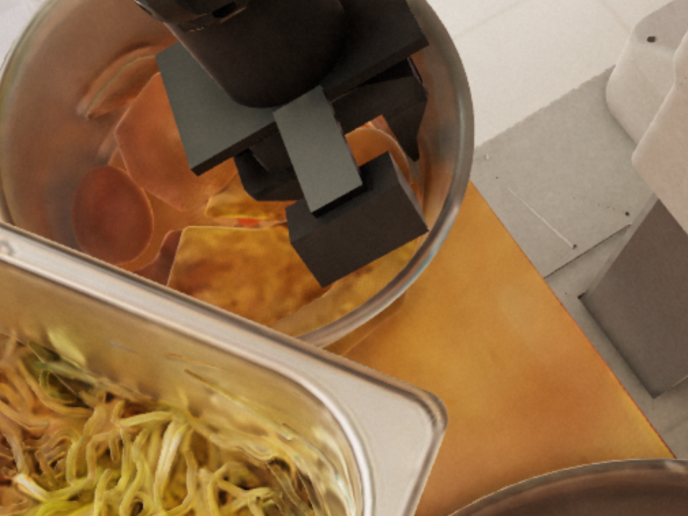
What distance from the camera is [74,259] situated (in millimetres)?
352

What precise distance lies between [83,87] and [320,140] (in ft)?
0.571

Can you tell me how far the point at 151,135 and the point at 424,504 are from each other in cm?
21.0

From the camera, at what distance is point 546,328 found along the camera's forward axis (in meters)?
0.495

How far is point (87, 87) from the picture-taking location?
1.604ft

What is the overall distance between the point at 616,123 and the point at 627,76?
0.076 metres

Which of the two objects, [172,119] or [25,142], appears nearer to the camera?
[25,142]

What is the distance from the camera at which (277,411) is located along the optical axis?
387mm

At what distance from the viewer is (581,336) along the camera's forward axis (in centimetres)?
49.3

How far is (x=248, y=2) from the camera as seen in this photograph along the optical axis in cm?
34.9

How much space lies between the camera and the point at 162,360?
38.8 centimetres

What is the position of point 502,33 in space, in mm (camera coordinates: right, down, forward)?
(213, -302, 1404)

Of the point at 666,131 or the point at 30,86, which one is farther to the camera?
the point at 666,131

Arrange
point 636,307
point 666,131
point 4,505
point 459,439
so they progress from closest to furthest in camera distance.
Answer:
point 4,505, point 459,439, point 666,131, point 636,307

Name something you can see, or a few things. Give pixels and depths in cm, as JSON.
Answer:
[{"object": "brown egg", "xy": [100, 202], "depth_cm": 47.7}]

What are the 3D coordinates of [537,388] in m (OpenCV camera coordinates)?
(0.090, 0.061, 0.486)

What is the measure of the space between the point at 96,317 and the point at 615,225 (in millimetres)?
778

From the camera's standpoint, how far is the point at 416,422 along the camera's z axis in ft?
1.090
